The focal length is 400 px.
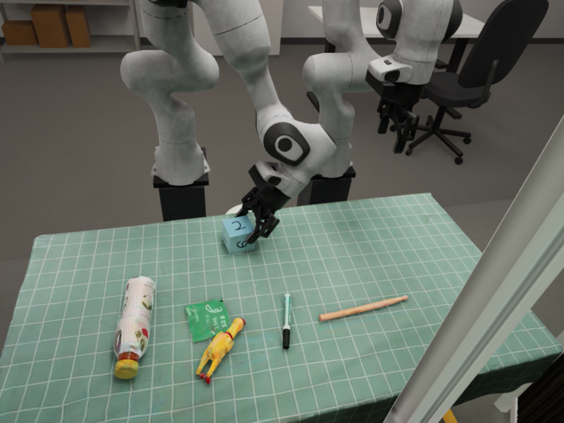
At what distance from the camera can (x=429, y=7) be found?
729 mm

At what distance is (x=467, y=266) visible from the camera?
3.561 feet

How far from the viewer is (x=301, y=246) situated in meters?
1.09

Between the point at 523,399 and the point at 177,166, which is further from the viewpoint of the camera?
the point at 523,399

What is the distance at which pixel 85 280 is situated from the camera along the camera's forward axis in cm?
94.4

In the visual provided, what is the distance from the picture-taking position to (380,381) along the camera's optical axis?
0.81m

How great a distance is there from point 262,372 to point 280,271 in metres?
0.27

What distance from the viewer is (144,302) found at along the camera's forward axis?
2.767 ft

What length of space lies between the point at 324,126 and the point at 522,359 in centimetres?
80.8

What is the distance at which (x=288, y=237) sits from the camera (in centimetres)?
111.5

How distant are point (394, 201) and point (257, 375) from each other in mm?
732

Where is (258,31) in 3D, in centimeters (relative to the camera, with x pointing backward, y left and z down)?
(-76.9, 4.6, -35.0)

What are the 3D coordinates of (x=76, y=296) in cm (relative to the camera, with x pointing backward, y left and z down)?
(-90.8, 47.3, 19.6)

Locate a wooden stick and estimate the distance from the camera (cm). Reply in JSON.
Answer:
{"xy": [390, 300], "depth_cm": 95.5}

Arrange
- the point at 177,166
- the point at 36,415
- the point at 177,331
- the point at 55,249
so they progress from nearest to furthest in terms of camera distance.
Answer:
the point at 36,415 → the point at 177,331 → the point at 55,249 → the point at 177,166

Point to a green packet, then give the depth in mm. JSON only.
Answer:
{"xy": [215, 312], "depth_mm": 896}

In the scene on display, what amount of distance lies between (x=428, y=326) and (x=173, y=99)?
0.90 metres

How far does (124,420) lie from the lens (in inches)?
28.19

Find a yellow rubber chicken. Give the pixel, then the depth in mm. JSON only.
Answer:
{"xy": [216, 351], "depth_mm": 796}

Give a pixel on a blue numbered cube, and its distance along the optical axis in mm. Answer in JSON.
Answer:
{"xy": [239, 228], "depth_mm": 1028}

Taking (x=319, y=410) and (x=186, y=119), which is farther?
(x=186, y=119)
